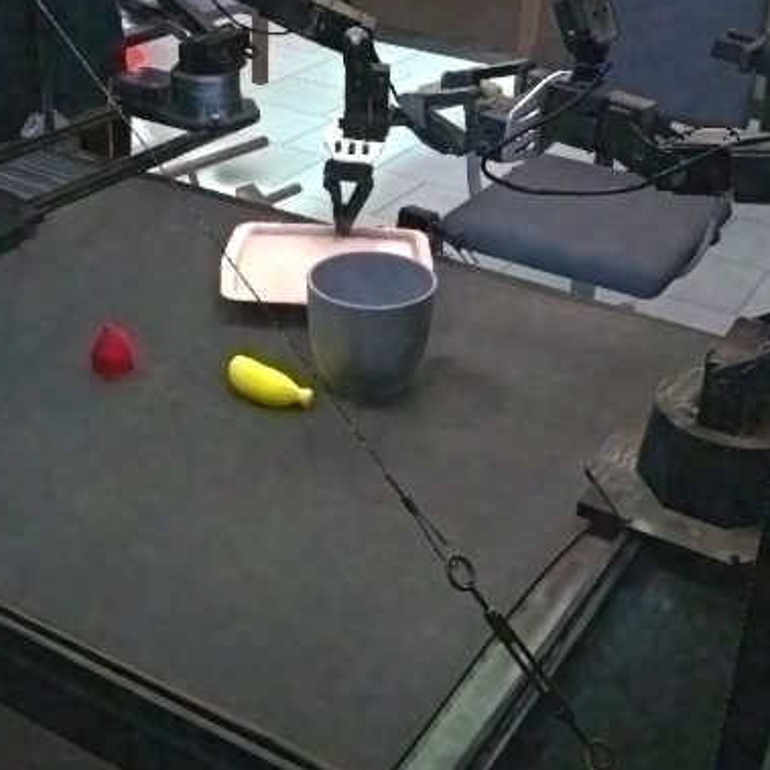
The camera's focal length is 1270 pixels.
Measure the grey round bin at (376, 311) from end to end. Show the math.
Real size ≈ 14.9 cm
Edges: (371, 250), (371, 397)
Size in pixels = 397 - 250 = 147 px
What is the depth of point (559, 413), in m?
1.212
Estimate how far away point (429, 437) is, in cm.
116.2
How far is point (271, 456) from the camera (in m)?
1.122
